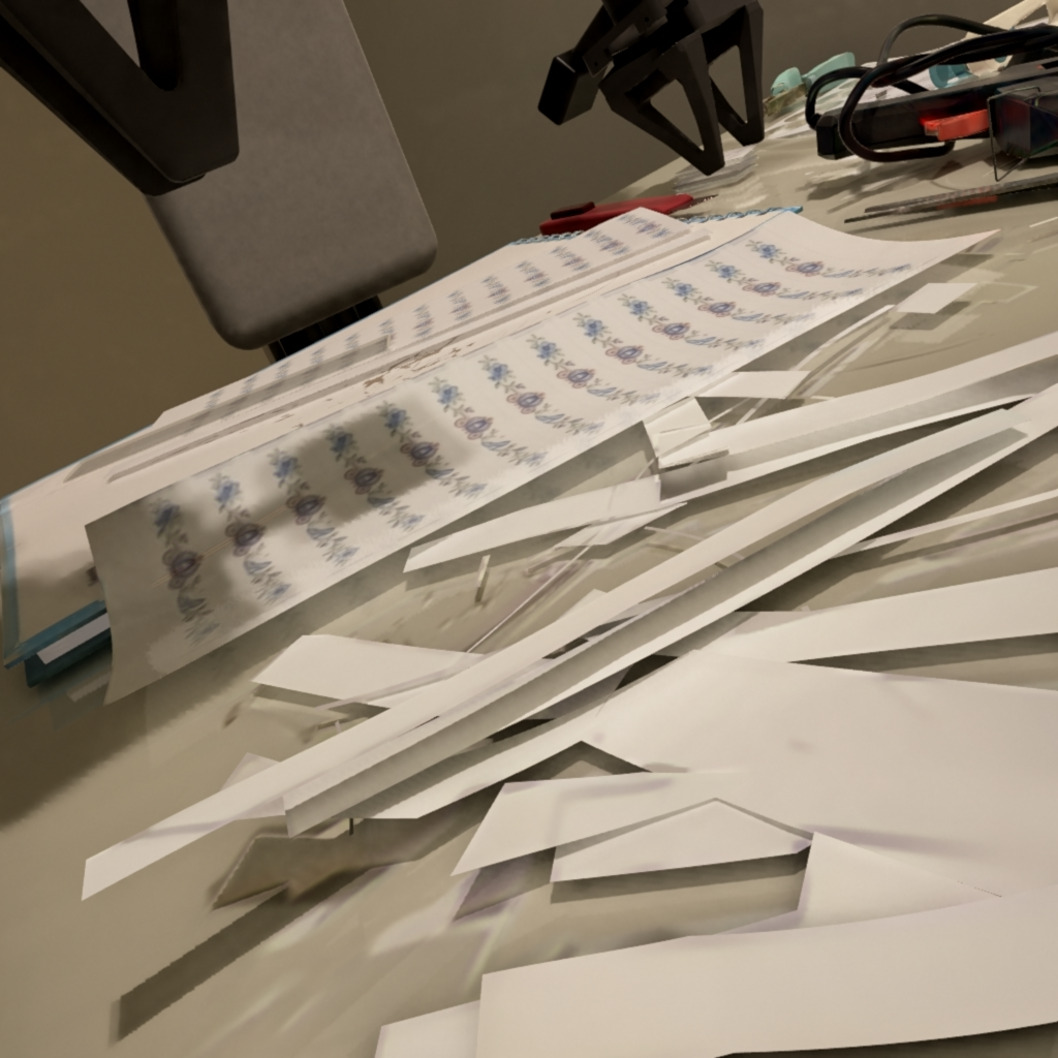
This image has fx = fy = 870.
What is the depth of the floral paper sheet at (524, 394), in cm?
31.3
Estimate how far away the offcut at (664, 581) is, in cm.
15.4
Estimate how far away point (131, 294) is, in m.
1.960
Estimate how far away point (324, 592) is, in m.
0.243
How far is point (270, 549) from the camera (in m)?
0.263
